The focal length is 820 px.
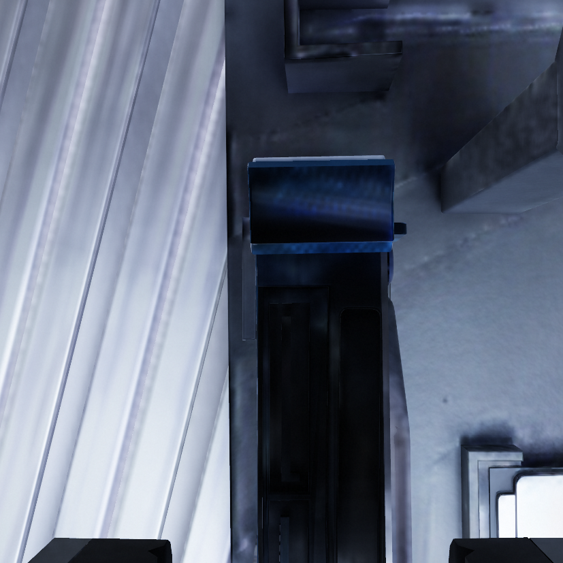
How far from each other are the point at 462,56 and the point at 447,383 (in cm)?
9.9

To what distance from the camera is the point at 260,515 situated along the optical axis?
0.10 meters

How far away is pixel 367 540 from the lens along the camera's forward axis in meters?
0.10

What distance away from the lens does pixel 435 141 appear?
24.8 cm

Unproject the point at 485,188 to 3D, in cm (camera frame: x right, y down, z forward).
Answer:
(4.7, -2.2, 19.0)

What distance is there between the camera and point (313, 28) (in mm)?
250

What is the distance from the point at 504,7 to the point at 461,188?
0.230 ft

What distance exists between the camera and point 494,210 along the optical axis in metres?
0.24

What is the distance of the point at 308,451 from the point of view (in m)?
0.10

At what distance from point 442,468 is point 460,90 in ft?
0.37

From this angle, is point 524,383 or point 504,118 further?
point 524,383

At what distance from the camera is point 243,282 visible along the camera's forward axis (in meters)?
0.21

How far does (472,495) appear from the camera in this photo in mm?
235

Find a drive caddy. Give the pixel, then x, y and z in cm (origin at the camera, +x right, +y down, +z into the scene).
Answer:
[356, 483], at (0.9, 2.5, 10.3)

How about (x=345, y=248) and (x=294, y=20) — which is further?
(x=294, y=20)

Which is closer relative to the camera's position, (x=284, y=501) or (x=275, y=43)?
(x=284, y=501)

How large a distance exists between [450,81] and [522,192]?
0.215 ft

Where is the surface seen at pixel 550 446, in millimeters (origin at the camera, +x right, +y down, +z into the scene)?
(81, 50, 245)
